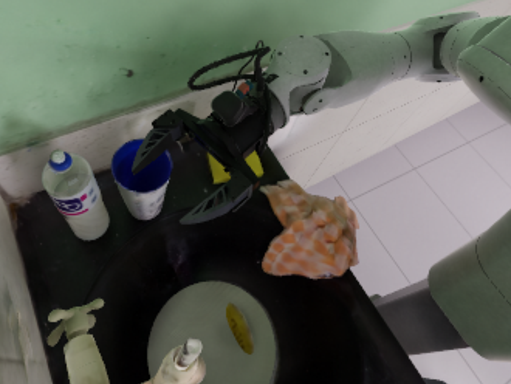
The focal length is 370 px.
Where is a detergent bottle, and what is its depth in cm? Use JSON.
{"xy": [73, 188], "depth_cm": 48.9}
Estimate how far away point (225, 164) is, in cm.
45.7
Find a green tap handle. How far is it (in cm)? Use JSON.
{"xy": [75, 318], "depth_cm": 35.5}
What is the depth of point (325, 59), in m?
0.482
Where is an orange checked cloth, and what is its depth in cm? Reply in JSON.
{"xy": [315, 225], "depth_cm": 70.2}
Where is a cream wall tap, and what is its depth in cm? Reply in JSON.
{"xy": [172, 377], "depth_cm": 29.1}
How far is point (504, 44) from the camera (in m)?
0.360
